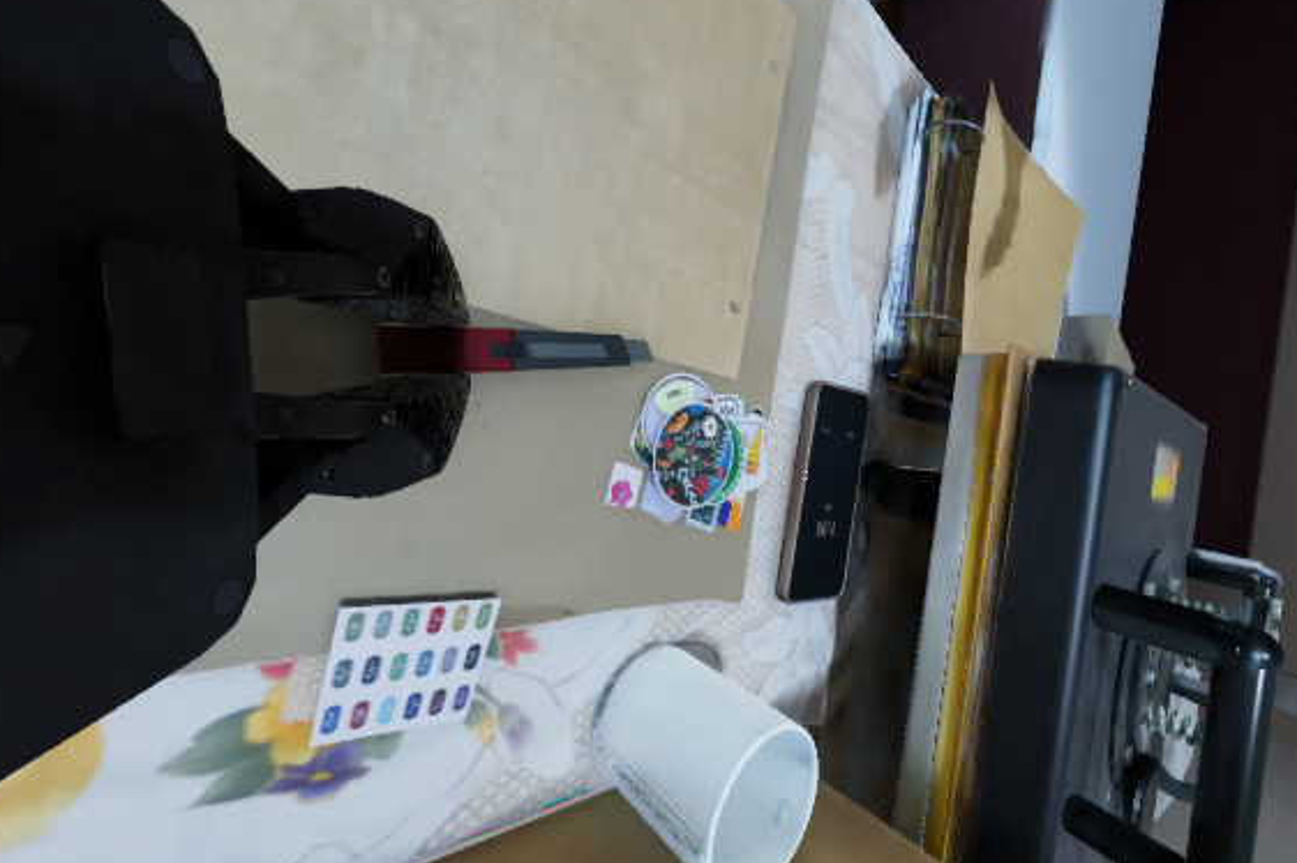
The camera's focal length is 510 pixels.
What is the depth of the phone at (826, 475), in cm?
36.6
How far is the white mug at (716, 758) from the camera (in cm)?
23.5
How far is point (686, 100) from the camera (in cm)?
27.4
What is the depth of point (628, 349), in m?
0.25
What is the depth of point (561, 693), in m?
0.27
